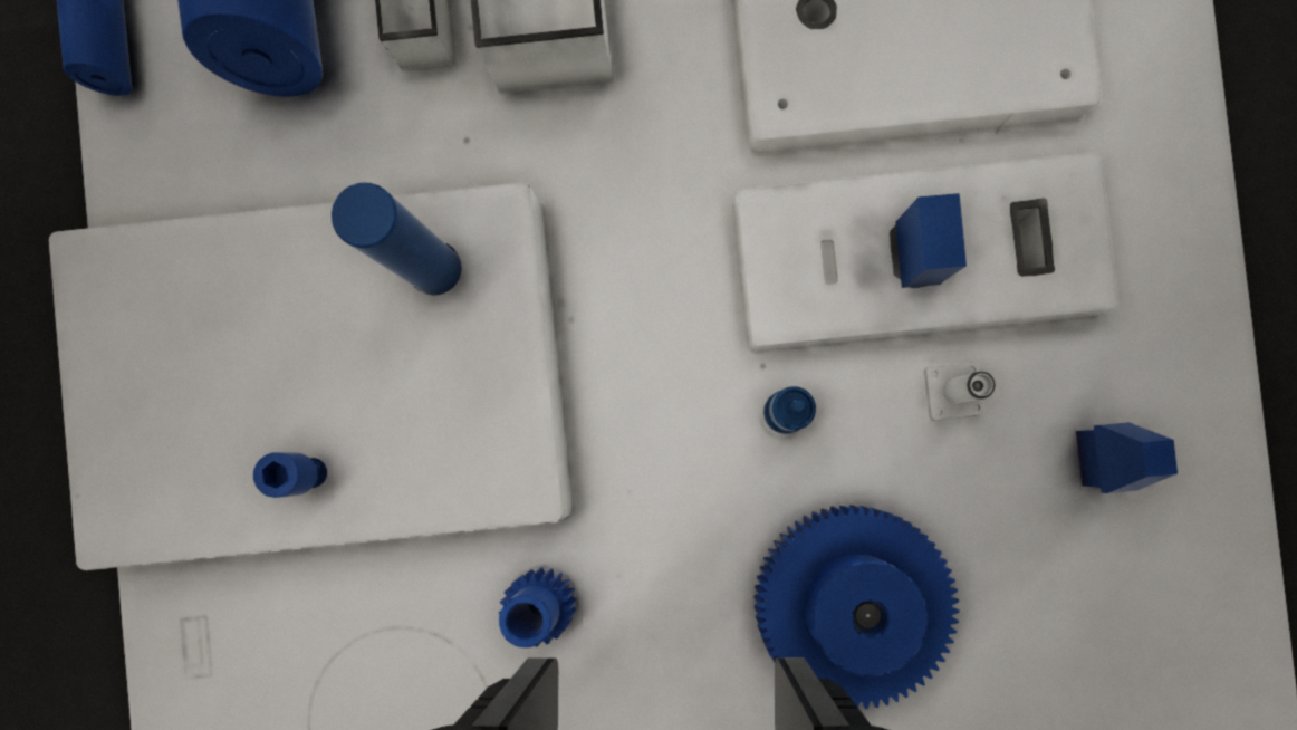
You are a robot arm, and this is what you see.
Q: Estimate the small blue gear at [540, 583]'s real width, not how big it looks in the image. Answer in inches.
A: Looks like 1.1 in.
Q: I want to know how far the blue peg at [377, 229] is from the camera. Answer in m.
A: It's roughly 0.126 m from the lens.
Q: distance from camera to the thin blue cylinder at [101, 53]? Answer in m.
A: Roughly 0.165 m.
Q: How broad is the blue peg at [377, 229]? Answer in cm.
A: Somewhere near 1.5 cm.
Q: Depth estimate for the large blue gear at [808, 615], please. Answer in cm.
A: It's 15.9 cm away.
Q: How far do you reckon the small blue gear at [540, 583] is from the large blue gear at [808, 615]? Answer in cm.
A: Approximately 8.3 cm.
